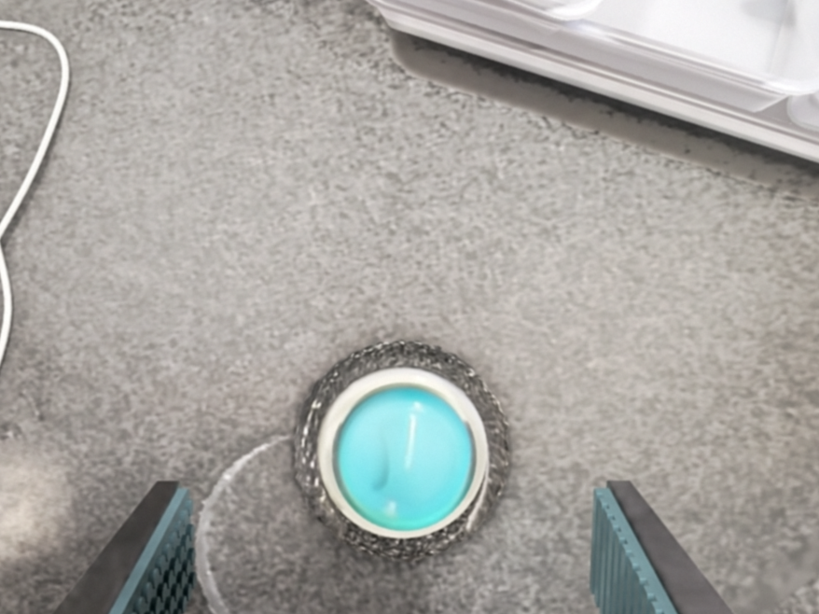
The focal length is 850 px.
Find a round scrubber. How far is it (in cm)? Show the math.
Location: (409, 484)
Edge pixels: (401, 339), (401, 559)
Size in pixels = 559 − 339 = 220 px
Physical size ≈ 8.8 cm
Distance = focal length × physical size / size in pixels = 850 × 8.8 / 220 = 34.0 cm
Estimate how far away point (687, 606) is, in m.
0.129
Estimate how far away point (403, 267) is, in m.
0.373
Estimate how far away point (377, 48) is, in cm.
38.8
